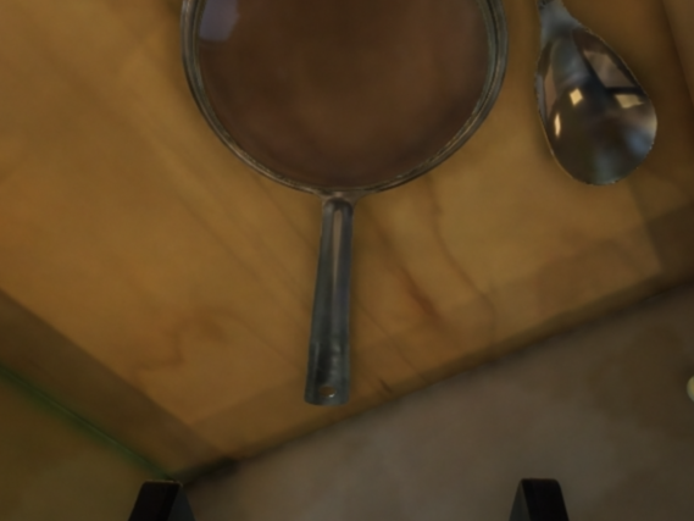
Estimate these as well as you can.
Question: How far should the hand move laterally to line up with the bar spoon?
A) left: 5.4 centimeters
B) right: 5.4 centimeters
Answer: B

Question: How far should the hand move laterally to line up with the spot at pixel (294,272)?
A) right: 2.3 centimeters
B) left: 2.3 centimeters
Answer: B

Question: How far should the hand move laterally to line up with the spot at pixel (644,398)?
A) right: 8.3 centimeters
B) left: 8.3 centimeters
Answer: A

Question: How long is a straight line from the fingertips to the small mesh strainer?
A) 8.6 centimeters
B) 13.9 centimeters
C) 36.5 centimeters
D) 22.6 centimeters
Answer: A

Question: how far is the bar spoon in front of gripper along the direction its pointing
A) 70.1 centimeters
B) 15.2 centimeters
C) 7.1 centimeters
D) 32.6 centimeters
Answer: C

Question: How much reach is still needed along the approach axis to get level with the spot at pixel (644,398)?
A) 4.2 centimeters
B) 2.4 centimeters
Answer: A

